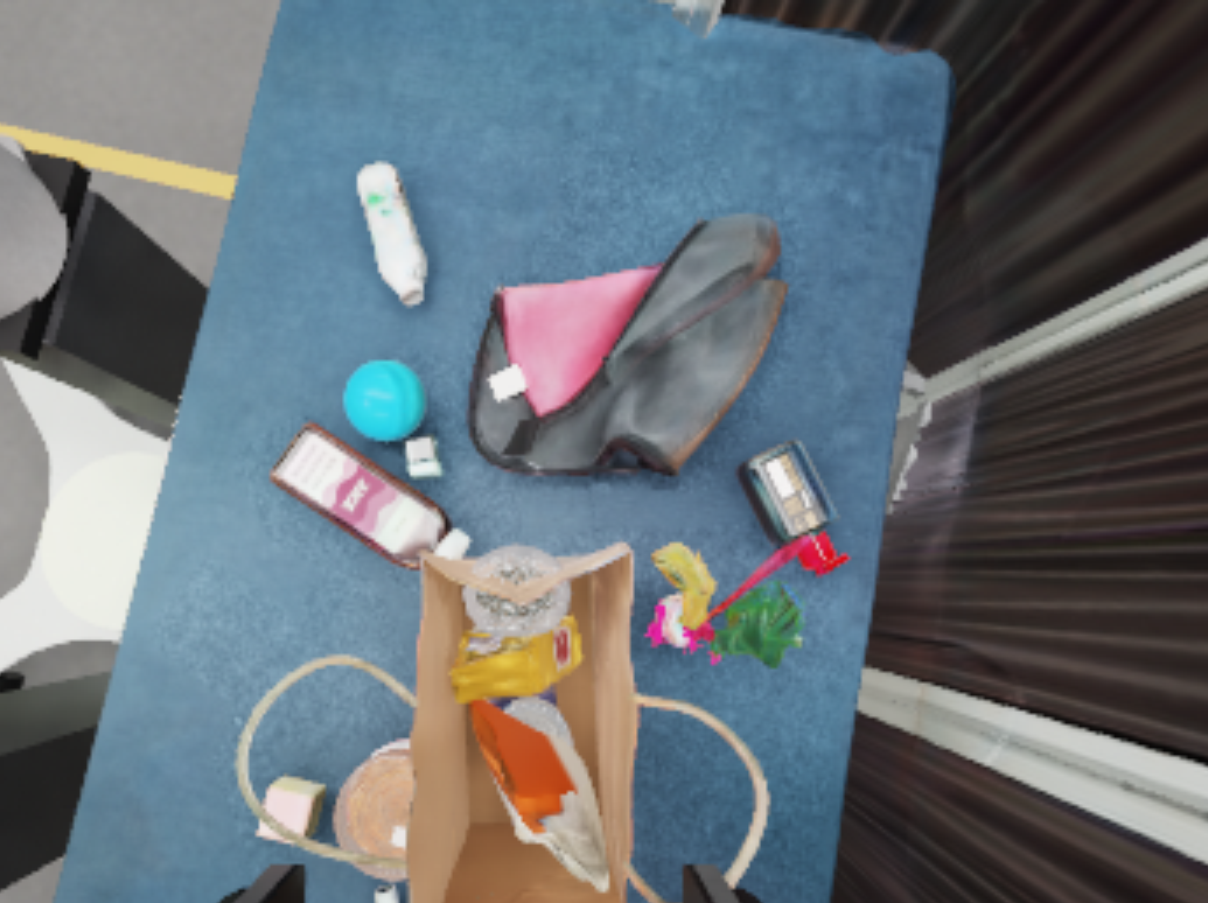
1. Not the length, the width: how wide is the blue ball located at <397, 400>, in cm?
6.2 centimetres
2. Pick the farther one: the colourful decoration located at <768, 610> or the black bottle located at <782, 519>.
The black bottle
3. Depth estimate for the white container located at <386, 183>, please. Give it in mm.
600 millimetres
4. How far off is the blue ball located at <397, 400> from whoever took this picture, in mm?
550 millimetres
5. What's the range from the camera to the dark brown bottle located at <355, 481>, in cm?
55.9 centimetres
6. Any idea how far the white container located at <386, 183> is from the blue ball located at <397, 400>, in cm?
19.1 centimetres
